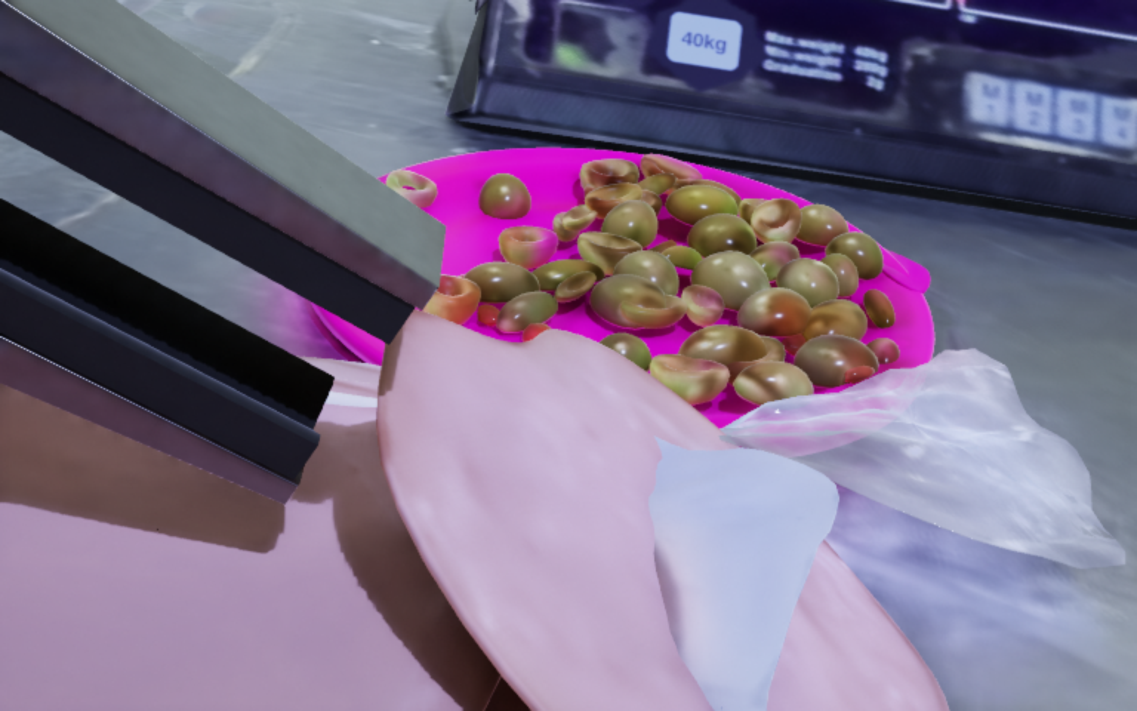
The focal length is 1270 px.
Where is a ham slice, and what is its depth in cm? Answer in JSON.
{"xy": [520, 508], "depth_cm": 19.7}
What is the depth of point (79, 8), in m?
0.166
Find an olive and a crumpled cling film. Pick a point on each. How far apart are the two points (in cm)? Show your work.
Olive: at (512, 199), depth ≈ 39.6 cm
Crumpled cling film: at (1017, 485), depth ≈ 27.8 cm
Difference in the image plane ≈ 13.9 cm
Depth difference = 39.6 − 27.8 = 11.8 cm
Straight-line distance = √(difference in the image plane² + depth difference²) = √(13.9² + 11.8²) = 18.2 cm
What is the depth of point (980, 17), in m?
0.477
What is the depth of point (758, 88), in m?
0.462
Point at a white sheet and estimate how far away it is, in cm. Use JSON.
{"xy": [761, 523], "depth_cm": 21.3}
